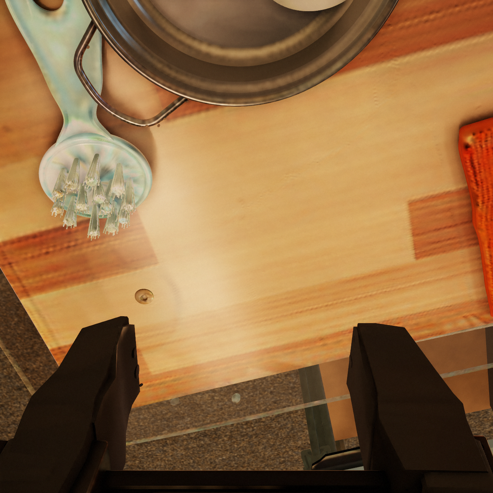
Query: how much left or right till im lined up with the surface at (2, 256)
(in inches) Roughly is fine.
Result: 4 in to the left
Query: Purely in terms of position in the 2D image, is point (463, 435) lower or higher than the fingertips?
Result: lower
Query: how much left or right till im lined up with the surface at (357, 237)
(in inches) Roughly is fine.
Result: 2 in to the right
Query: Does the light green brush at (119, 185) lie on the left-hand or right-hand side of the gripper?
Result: left
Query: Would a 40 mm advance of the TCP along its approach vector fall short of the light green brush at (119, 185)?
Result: yes
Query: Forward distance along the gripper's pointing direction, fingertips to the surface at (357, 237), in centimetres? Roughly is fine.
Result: approximately 10 cm
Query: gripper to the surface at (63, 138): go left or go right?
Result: left
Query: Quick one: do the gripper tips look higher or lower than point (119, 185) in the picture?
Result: lower
